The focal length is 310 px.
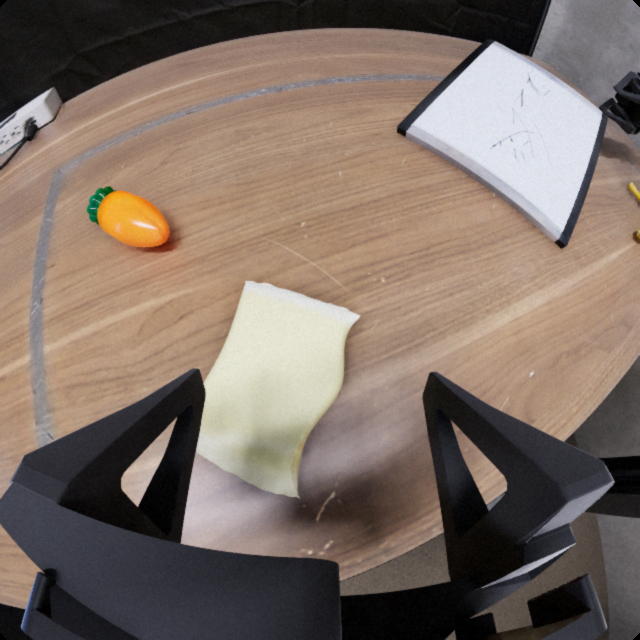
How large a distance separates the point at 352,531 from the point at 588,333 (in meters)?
0.26

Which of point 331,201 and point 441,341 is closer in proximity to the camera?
point 441,341

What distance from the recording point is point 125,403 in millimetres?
173

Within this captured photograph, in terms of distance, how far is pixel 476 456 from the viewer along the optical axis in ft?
0.56

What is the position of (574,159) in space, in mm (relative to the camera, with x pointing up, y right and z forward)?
(187, 296, 237)

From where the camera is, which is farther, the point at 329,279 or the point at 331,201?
the point at 331,201

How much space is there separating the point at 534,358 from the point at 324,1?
2.230 ft

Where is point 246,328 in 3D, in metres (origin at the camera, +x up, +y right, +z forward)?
(-0.005, -0.043, 0.178)

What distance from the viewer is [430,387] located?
11.2cm

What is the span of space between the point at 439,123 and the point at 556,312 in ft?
0.73

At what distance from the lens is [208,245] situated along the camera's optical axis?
217 mm

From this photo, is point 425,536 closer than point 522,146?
Yes

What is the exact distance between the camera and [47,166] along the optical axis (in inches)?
10.15

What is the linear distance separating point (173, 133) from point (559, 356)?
0.43 meters

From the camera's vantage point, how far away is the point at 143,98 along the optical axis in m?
0.30

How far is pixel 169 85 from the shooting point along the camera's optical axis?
31.6cm

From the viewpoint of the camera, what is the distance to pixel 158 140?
265 millimetres
